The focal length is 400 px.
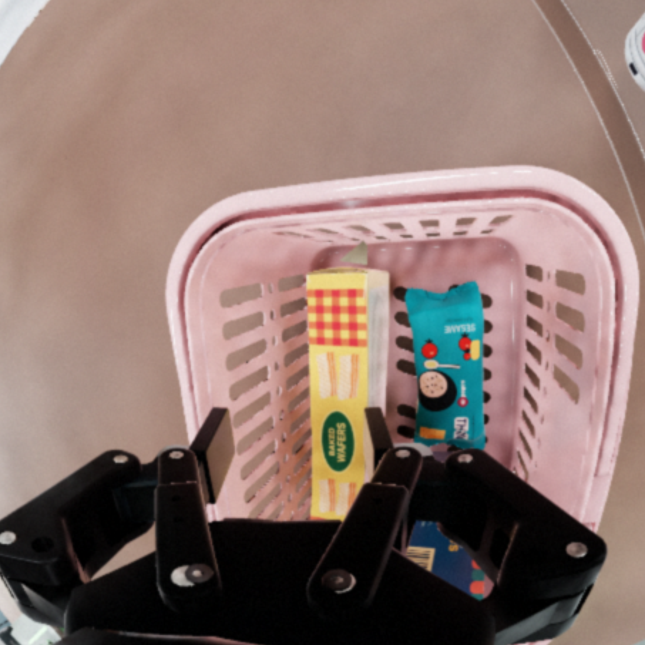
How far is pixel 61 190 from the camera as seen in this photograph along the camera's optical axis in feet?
1.28

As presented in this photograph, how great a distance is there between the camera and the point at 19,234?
0.43 metres

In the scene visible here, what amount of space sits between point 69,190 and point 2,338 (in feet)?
0.94

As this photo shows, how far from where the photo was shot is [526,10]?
0.22 metres

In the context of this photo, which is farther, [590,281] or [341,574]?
[590,281]

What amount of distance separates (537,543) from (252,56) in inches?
14.86

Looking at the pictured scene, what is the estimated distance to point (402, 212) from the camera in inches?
5.76

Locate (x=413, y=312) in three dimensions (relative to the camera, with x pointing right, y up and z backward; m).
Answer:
(0.061, 0.006, -0.266)

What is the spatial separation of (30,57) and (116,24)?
200mm

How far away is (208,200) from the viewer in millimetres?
333

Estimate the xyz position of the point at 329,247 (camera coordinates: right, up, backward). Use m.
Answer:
(0.005, 0.056, -0.296)

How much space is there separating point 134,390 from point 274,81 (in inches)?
13.41

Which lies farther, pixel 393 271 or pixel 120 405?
pixel 120 405

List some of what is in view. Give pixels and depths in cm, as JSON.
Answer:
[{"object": "pink basket", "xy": [228, 252], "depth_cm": 18.6}, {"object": "teal snack packet", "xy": [440, 406], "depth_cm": 26.7}]

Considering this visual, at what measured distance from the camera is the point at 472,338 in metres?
0.25

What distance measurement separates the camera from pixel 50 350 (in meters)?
0.44

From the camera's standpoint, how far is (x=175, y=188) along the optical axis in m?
0.34

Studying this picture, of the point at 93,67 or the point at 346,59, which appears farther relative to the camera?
the point at 93,67
